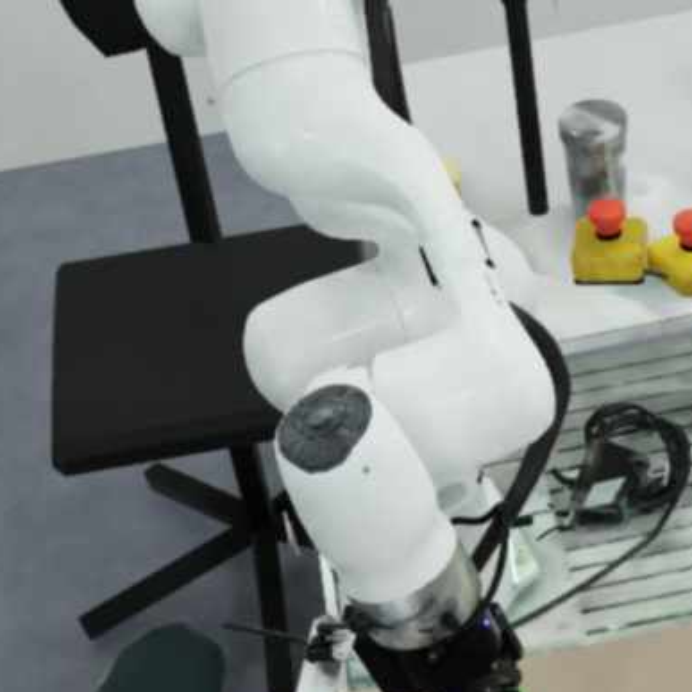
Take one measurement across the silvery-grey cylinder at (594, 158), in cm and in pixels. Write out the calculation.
Real size ≈ 6.4 cm
Edges: (565, 162), (625, 154)
Size in pixels = √((625 - 565)² + (162 - 154)²) = 61 px
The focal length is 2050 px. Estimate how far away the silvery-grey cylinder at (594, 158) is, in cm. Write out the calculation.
Depth = focal length × real size / size in pixels = 2050 × 6.4 / 61 = 215.1 cm
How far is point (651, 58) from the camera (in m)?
2.473
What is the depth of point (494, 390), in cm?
139.0
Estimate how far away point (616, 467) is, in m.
2.091
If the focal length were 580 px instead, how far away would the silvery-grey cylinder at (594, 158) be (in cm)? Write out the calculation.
Depth = focal length × real size / size in pixels = 580 × 6.4 / 61 = 60.9 cm
